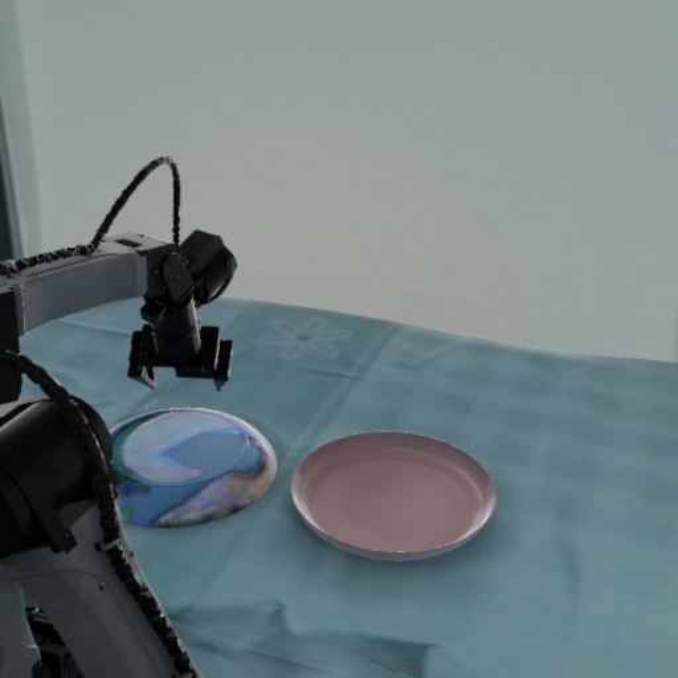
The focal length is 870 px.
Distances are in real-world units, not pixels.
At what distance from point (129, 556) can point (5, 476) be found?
104 mm

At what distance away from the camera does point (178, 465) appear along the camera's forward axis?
1090 millimetres

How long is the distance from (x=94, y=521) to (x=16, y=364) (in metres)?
0.106

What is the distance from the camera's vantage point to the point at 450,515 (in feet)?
3.466

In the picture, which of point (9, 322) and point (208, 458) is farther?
point (208, 458)

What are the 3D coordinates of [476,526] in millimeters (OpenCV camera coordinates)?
(161, 221, 1023)

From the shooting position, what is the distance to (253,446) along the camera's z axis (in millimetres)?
1133

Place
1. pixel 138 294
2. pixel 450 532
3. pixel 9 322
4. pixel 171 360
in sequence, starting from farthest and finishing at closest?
pixel 171 360 → pixel 450 532 → pixel 138 294 → pixel 9 322

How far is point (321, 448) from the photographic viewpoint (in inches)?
44.70

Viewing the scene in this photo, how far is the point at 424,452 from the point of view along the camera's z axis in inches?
45.65

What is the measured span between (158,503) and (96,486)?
21.05 inches

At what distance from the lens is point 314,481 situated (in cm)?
110.6

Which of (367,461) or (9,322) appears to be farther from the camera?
(367,461)

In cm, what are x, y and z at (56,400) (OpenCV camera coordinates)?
(-16.6, 3.6, 50.9)

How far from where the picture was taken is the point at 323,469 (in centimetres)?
112.7

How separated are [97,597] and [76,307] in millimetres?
441

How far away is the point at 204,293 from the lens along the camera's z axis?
3.520 feet
